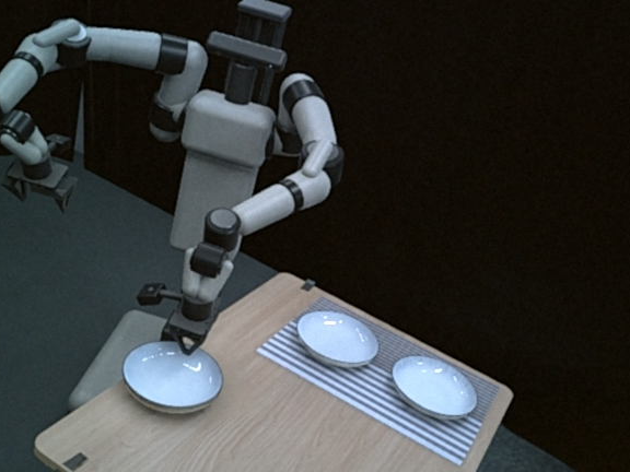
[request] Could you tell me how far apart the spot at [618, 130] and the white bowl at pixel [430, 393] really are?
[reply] 1.15 metres
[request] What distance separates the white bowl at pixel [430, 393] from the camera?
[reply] 1.48 metres
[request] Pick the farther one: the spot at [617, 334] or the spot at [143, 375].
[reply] the spot at [617, 334]
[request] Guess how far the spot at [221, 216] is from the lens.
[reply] 1.26 metres
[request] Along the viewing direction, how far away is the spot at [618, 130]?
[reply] 2.17 metres
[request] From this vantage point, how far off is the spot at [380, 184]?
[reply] 2.66 metres
